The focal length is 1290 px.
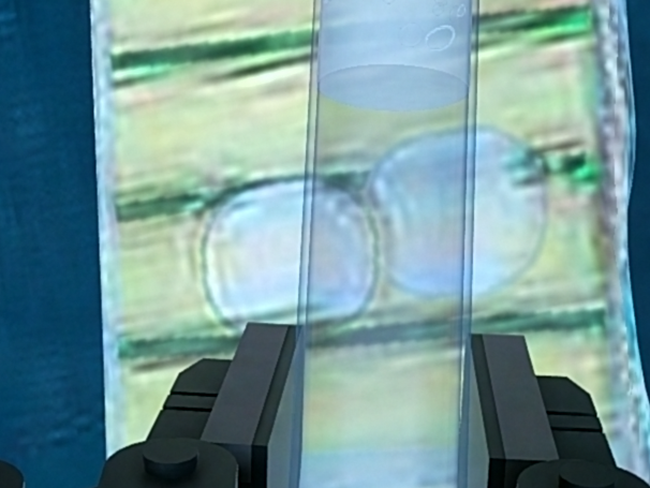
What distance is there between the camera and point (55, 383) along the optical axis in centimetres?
34.1

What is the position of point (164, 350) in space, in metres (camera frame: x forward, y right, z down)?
(0.266, -0.033, 0.022)

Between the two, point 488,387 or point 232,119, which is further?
point 232,119

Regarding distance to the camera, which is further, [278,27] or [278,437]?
[278,27]

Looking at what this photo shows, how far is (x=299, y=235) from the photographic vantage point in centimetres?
26.3

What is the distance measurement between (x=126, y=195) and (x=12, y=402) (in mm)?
100

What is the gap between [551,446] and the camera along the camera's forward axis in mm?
124

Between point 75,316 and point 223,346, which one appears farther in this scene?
point 75,316

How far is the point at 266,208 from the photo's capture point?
26.4 cm

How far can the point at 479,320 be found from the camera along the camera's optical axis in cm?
25.8

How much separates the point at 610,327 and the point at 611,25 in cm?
6.1

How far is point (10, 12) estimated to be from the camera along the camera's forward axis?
34.6 centimetres

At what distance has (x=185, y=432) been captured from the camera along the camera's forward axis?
0.440 ft

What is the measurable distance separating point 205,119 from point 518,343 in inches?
5.15

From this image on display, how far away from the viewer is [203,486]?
0.112m

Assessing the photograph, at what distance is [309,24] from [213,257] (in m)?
0.052

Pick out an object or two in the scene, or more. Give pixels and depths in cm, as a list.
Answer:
- clear tube (398, 257): 14.1 cm

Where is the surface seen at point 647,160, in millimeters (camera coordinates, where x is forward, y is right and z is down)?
(324, 81, -21)
